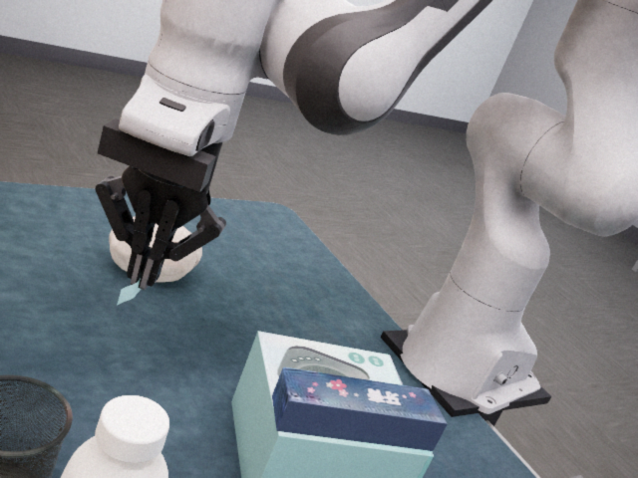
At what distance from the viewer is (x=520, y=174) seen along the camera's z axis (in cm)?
90.7

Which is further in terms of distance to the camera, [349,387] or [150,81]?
[349,387]

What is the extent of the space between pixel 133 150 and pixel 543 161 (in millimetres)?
499

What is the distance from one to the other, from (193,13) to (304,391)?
13.42 inches

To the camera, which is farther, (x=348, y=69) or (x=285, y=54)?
(x=285, y=54)

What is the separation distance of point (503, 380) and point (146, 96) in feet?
2.11

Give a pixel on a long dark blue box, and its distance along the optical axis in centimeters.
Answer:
(377, 402), 69.8 centimeters

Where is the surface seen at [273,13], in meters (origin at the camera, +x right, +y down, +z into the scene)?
(-0.039, -0.193, 0.632)

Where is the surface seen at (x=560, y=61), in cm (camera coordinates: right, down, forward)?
(28.0, -20.6, 85.8)

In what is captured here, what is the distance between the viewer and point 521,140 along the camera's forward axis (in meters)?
0.90

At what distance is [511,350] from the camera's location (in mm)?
998

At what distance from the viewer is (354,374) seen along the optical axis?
2.598 ft

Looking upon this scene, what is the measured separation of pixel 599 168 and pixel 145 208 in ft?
1.64

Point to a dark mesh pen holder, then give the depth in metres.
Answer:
[36,452], 0.561 metres

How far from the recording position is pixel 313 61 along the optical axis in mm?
571

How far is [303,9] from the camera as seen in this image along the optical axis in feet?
2.00

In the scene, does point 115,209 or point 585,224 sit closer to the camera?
point 115,209

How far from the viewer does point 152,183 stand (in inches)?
26.92

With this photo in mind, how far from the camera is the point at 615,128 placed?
0.84 m
